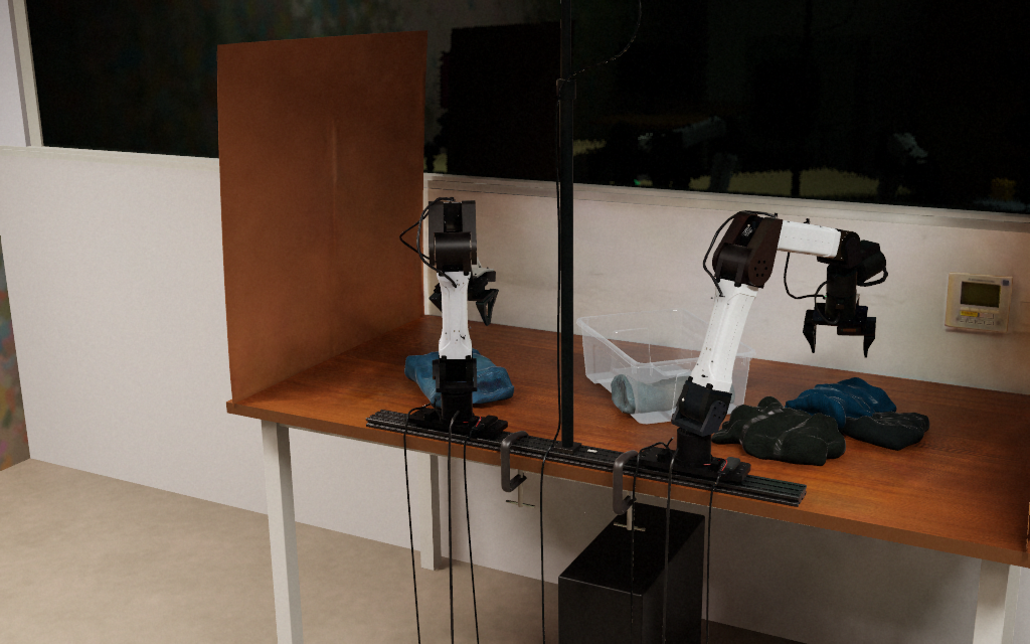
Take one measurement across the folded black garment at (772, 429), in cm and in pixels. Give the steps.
True size: about 22.9 cm
Endpoints: (730, 415), (842, 453)
Apparent size = sqrt((842 - 730)^2 + (453 - 415)^2) = 118 px
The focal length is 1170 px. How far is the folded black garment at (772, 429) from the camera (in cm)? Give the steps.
Distance from the camera = focal length * true size / apparent size = 1170 * 22.9 / 118 = 227.1 cm
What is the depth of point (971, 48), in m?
2.500
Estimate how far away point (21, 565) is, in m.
3.440
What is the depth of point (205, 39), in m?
3.448
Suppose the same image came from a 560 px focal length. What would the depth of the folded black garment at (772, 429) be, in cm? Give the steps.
Distance from the camera = focal length * true size / apparent size = 560 * 22.9 / 118 = 108.7 cm
